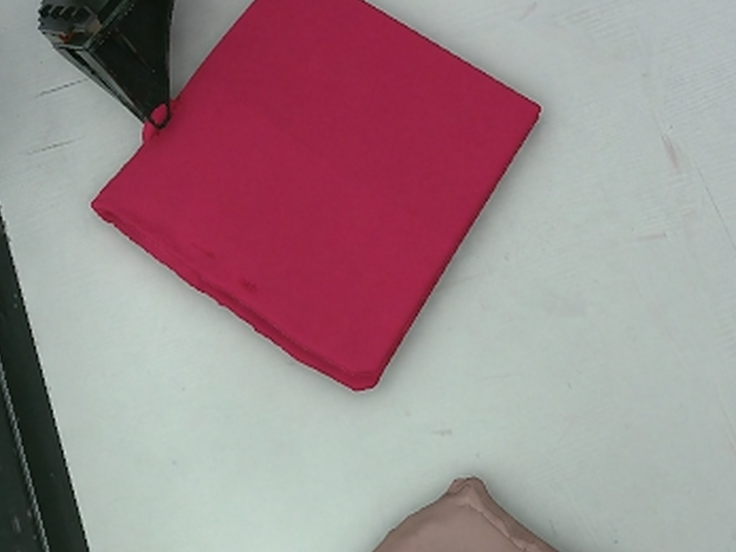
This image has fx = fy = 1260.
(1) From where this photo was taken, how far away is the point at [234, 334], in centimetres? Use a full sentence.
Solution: The depth of the point at [234, 334] is 80.5 cm.
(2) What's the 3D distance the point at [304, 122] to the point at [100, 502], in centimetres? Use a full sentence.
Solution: From the point at [304, 122] to the point at [100, 502] it is 27.3 cm.
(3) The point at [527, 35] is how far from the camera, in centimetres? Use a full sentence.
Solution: The point at [527, 35] appears at a camera distance of 86.7 cm.
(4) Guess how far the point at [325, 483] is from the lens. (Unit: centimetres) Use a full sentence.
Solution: Measured from the camera, the point at [325, 483] is 77.7 cm away.
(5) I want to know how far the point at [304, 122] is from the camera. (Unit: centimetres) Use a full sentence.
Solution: The depth at the point at [304, 122] is 81.9 cm.
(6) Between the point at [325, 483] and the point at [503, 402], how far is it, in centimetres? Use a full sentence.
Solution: Measured in 3D, the distance from the point at [503, 402] to the point at [325, 483] is 12.2 cm.
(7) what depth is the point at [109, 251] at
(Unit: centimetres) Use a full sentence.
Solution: The z-distance from the camera to the point at [109, 251] is 82.2 cm.
